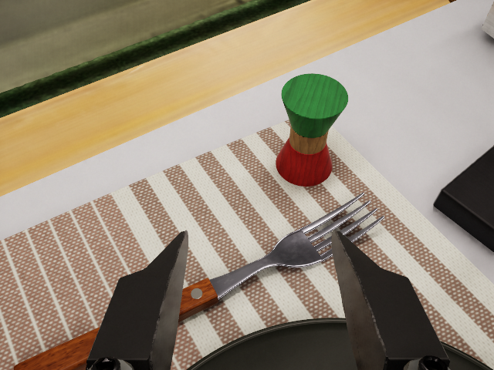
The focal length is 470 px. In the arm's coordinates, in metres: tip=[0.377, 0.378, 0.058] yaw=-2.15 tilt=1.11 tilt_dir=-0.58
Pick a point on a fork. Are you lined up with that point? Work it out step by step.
Fork: pixel (192, 304)
Spot straight below the gripper: (254, 340)
Gap right in the image ≈ -0.031 m
Gap up in the image ≈ 0.014 m
Image right, in the arm's axes = (cos(yaw), sin(yaw)) = (cos(-2.15), sin(-2.15)) = (-0.547, -0.837)
Image up, in the arm's axes = (-sin(yaw), cos(yaw)) = (0.837, -0.547)
Move = gap right × image right + gap up × image up = -0.031 × (-0.547, -0.837) + 0.014 × (0.837, -0.547) = (0.029, 0.018) m
New position = tip + move = (0.377, 0.378) + (0.029, 0.018) = (0.406, 0.396) m
Distance to move = √(0.029² + 0.018²) = 0.034 m
Lined up (within 0.02 m)? 0.034 ≥ 0.02, so no
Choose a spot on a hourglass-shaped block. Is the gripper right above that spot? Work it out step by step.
Hourglass-shaped block: pixel (324, 94)
Spot straight below the gripper: (254, 340)
Gap right in the image ≈ 0.038 m
Gap up in the image ≈ 0.112 m
Image right, in the arm's axes = (cos(yaw), sin(yaw)) = (cos(-2.15), sin(-2.15)) = (-0.547, -0.837)
Image up, in the arm's axes = (-sin(yaw), cos(yaw)) = (0.837, -0.547)
Move = gap right × image right + gap up × image up = 0.038 × (-0.547, -0.837) + 0.112 × (0.837, -0.547) = (0.073, -0.093) m
New position = tip + move = (0.377, 0.378) + (0.073, -0.093) = (0.450, 0.285) m
Distance to move = √(0.073² + (-0.093)²) = 0.118 m
Lined up (within 0.02 m)? 0.118 ≥ 0.02, so no
